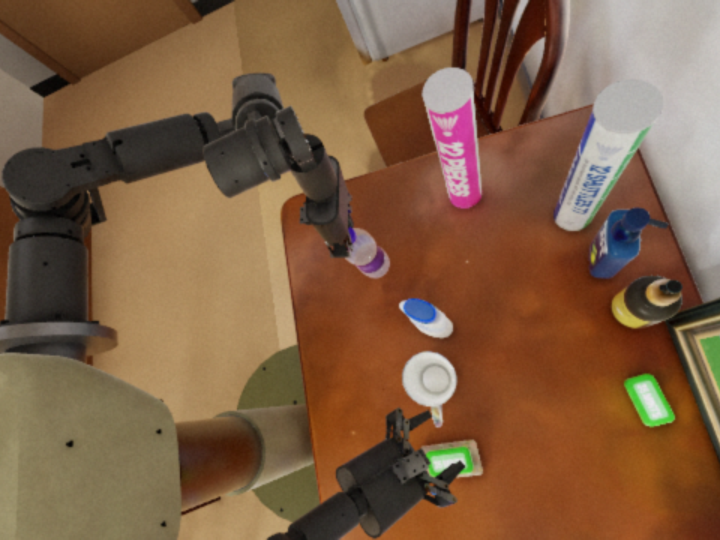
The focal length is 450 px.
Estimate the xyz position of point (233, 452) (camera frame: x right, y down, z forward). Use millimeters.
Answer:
(-222, 317, 763)

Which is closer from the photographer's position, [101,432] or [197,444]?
[101,432]

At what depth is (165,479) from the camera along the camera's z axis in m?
0.56

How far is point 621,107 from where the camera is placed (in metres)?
0.58

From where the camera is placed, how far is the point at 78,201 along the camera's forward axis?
0.58m

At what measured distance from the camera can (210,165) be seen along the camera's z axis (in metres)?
0.43

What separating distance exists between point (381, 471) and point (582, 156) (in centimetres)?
52.5

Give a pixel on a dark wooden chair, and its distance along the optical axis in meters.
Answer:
(537, 24), 0.974 meters

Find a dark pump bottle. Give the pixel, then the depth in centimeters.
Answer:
[632,308], 77.7 centimeters

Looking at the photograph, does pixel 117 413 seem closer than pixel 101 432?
No

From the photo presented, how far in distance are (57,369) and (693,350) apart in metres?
0.95

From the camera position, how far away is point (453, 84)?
2.149 feet

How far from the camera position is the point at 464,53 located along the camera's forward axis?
55.29 inches

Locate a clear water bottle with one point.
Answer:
(365, 257)

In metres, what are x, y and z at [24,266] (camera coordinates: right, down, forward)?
(-0.418, -0.005, 0.520)

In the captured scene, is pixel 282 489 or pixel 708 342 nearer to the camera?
pixel 708 342

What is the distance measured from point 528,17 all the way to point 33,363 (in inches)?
42.94

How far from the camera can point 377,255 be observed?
88.5 cm

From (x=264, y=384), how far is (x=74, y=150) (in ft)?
3.64

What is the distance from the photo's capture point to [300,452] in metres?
1.01
